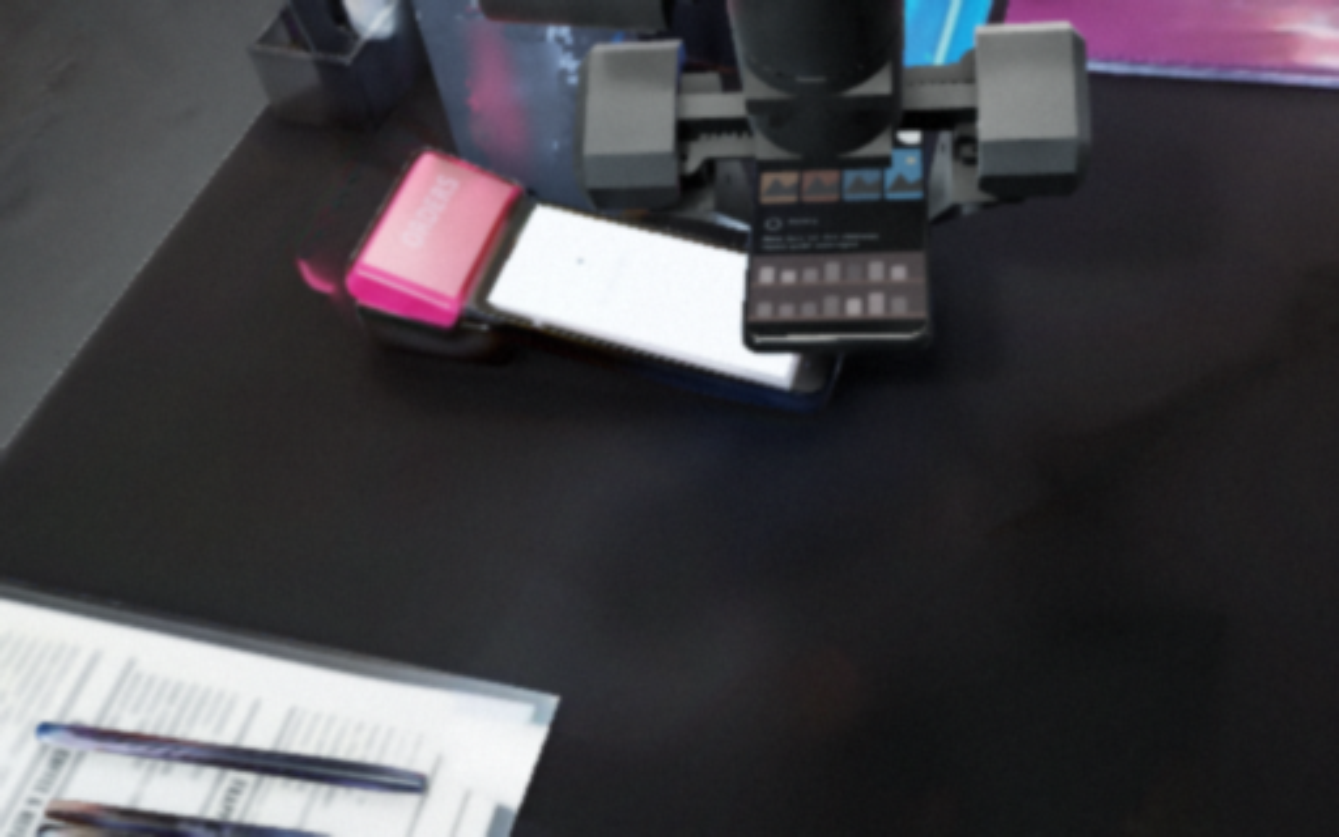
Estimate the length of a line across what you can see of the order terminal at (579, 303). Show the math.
True size ≈ 22.5 cm
Endpoints: (363, 235), (833, 384)
Size in the image = √((833 - 363)² + (384 - 235)²) = 493 px
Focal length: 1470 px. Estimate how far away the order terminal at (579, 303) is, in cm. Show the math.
Distance from the camera = focal length × true size / size in the image = 1470 × 22.5 / 493 = 67.1 cm
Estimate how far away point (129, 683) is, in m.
0.61
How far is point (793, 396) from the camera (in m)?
0.64
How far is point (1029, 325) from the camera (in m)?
0.67
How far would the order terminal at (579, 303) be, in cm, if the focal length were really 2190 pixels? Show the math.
Distance from the camera = focal length × true size / size in the image = 2190 × 22.5 / 493 = 99.9 cm
